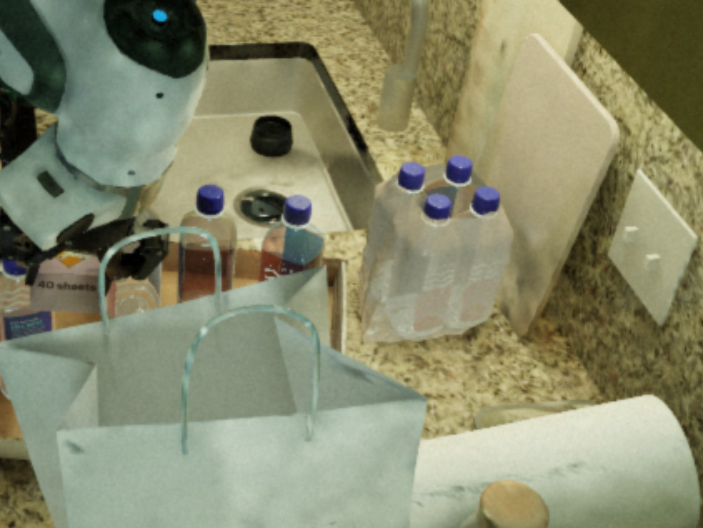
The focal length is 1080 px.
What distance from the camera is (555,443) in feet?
3.163

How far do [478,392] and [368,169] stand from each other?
0.475 metres

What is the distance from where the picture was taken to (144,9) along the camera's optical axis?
0.674 meters

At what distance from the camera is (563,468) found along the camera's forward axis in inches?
37.35

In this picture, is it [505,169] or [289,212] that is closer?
[289,212]

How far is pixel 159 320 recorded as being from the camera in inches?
28.23

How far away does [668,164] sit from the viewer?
42.64 inches

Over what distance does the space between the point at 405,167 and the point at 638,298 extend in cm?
29.4

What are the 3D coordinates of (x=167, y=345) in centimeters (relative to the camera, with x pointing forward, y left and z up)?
(73.6, 12.6, -5.6)

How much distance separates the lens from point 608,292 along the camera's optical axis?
3.979 feet

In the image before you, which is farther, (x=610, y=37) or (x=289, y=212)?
(x=289, y=212)

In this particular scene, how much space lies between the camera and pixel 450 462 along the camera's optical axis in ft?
3.124

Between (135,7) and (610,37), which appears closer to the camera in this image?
(610,37)

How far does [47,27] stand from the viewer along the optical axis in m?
0.691

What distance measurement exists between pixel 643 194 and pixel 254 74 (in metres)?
0.888

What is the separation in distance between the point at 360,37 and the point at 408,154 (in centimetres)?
35.6

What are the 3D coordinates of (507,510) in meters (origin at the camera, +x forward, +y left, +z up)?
(0.814, -0.116, -0.183)
